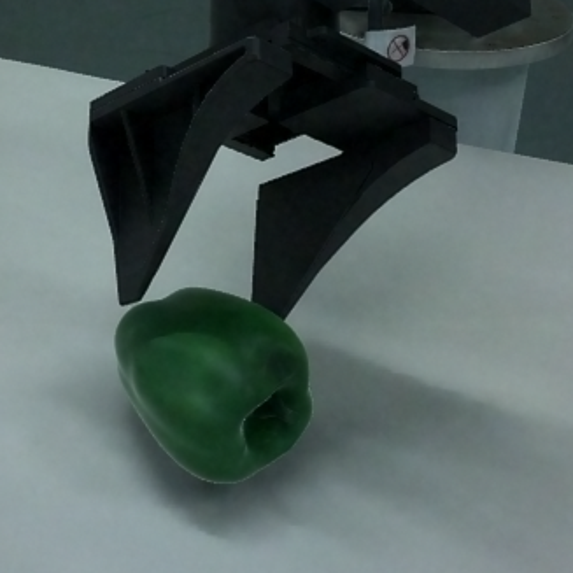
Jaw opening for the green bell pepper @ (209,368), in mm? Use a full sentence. A gripper closing on the green bell pepper @ (209,368) needs an opening of about 73 mm.
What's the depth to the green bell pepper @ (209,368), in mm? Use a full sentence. The camera sees the green bell pepper @ (209,368) at a depth of 457 mm.
